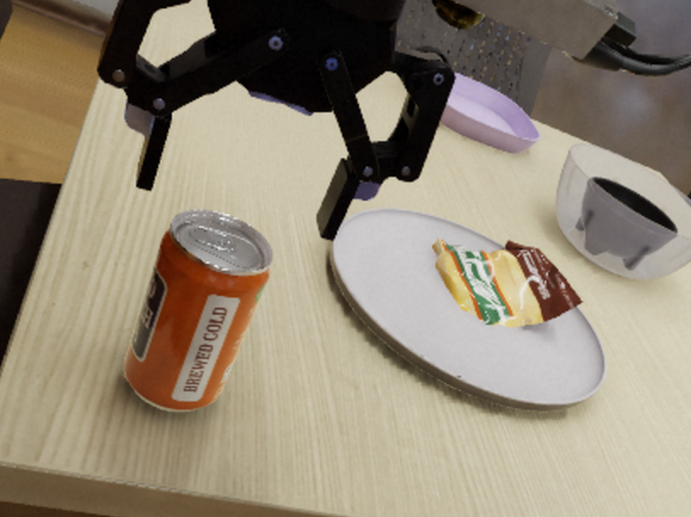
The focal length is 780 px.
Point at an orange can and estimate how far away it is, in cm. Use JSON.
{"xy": [167, 352], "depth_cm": 40.9}
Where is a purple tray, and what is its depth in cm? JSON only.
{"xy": [494, 118], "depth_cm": 117.8}
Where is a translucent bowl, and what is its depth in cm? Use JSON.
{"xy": [576, 208], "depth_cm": 86.5}
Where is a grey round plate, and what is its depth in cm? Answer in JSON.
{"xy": [491, 364], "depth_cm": 62.5}
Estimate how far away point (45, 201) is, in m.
1.01
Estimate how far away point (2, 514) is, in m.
1.12
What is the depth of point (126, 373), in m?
0.43
